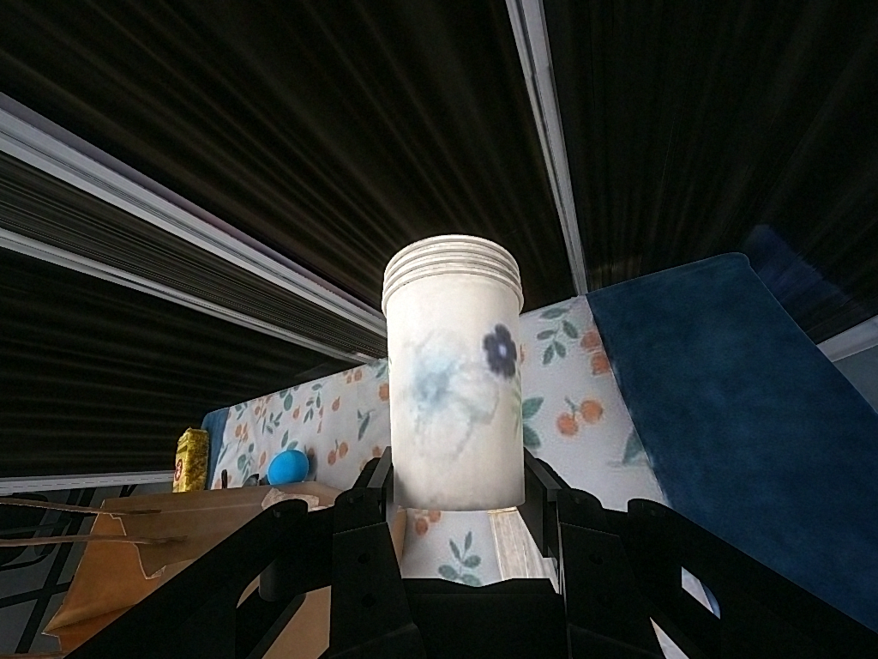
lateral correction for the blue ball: left
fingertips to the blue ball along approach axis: 33 cm
